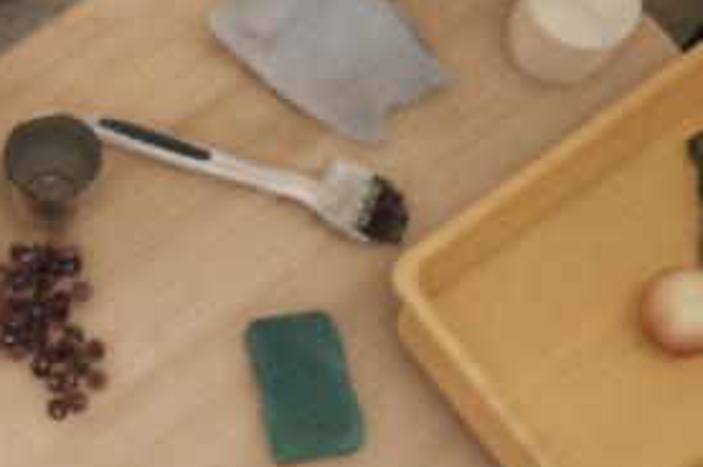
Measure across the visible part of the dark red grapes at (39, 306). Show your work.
Physical span: about 14.1 cm
Opposite edges: (25, 244), (65, 413)
Span in pixels = sqrt((65 - 25)^2 + (413 - 244)^2) = 174 px
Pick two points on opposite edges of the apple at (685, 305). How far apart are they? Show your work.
Physical span: about 7.1 cm
Opposite edges: (685, 266), (685, 357)
Span in pixels = 357 - 266 = 91 px
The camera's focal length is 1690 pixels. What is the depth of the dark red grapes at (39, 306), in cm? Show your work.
Depth = focal length * physical span / span in pixels = 1690 * 14.1 / 174 = 136.9 cm
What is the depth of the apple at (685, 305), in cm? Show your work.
Depth = focal length * physical span / span in pixels = 1690 * 7.1 / 91 = 131.9 cm
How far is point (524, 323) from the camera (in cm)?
135.8
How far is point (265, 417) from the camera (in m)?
1.303
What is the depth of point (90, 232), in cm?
136.6
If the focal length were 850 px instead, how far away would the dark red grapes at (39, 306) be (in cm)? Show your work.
Depth = focal length * physical span / span in pixels = 850 * 14.1 / 174 = 68.9 cm
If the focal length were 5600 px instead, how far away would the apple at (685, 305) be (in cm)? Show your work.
Depth = focal length * physical span / span in pixels = 5600 * 7.1 / 91 = 436.9 cm
